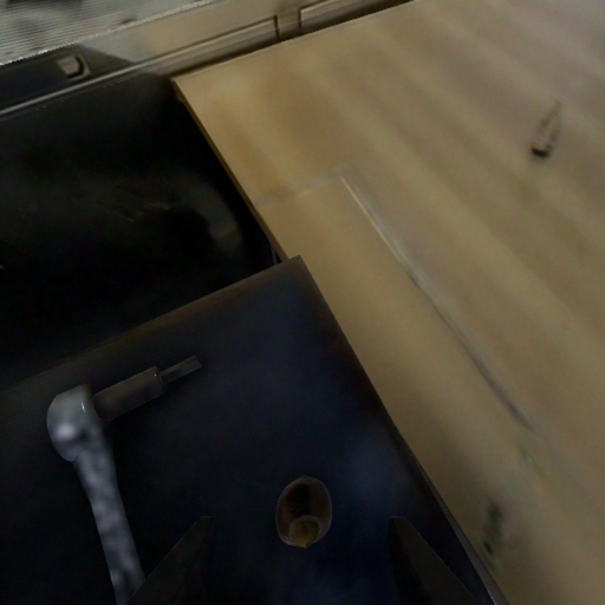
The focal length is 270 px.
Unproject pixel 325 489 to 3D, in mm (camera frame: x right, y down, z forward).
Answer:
(8, 68, 99)

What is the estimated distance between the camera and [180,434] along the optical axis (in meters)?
0.116

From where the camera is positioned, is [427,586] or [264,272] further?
[264,272]

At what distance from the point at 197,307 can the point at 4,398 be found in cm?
9.1

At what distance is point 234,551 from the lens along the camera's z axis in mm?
101

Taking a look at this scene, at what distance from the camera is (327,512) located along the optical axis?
3.59 inches

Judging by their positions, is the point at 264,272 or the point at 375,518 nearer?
the point at 375,518

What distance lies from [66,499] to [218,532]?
62 mm

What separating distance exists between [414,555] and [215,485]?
77mm

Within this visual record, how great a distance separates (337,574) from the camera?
0.099 meters

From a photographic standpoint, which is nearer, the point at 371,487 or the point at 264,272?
the point at 371,487

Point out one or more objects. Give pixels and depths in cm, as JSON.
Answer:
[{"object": "ratchet wrench", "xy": [71, 428], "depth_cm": 9.5}]

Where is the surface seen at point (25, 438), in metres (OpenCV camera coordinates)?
(-0.118, 0.058, 0.115)

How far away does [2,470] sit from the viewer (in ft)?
0.365

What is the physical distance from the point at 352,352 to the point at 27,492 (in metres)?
0.144

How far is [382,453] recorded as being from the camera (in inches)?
4.46

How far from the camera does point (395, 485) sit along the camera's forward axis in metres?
0.109

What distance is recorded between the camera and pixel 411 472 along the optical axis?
0.364ft
